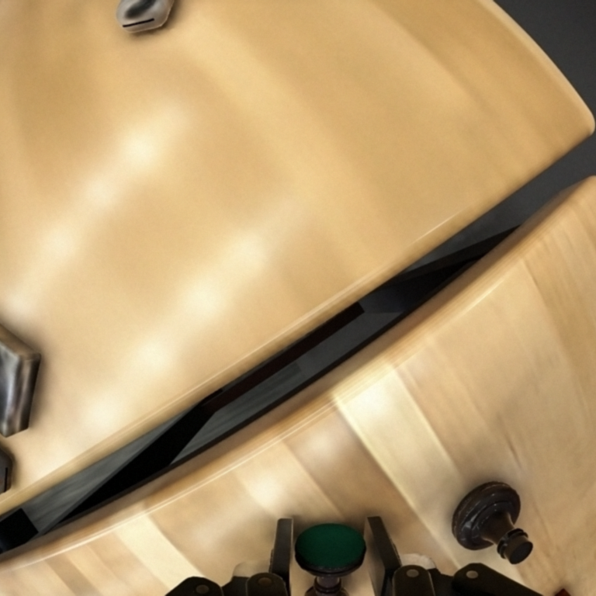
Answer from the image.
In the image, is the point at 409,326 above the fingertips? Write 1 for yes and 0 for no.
1.
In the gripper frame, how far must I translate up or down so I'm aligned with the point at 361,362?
Target offset 76 millimeters up.
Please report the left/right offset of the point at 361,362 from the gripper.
14 millimeters to the right, more or less.
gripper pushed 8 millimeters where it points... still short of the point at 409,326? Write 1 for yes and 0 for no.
1
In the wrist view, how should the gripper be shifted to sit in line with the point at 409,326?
36 millimeters to the right and 91 millimeters up should do it.
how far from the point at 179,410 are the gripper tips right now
roughly 84 millimeters
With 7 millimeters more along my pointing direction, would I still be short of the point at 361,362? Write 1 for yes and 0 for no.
1
